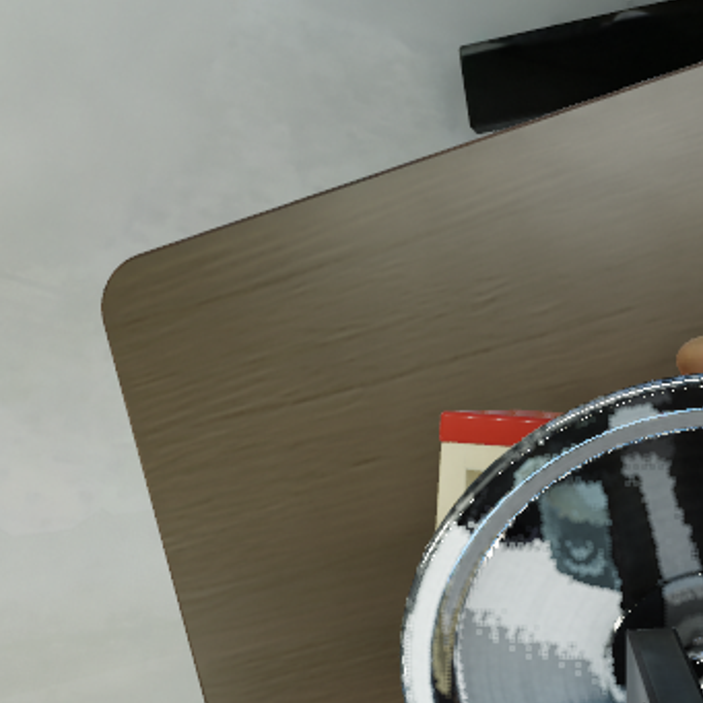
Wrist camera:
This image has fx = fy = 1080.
**Question:** Which object has the greater depth, the spot at pixel (374, 339) or the spot at pixel (499, 427)? Answer in JSON.
**Answer:** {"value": "spot at pixel (374, 339)"}

**Question:** depth of the spot at pixel (388, 116)
Answer in millimetres. Answer in JSON.
**Answer:** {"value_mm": 1073}

**Question:** Give me the direct distance from the spot at pixel (388, 116) to the spot at pixel (619, 170). Answer in millimetres. Answer in JSON.
**Answer:** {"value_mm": 794}

**Question:** I need to know which of the spot at pixel (619, 170) and the spot at pixel (172, 186) is farther from the camera. Answer in JSON.
**Answer:** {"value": "spot at pixel (172, 186)"}

**Question:** distance camera the spot at pixel (168, 328)
Answer in millimetres. Answer in JSON.
**Answer:** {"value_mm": 343}

**Question:** How far away does the spot at pixel (425, 308) sit from the point where this was shot? Answer in millimetres. Answer in JSON.
**Answer:** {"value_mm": 317}

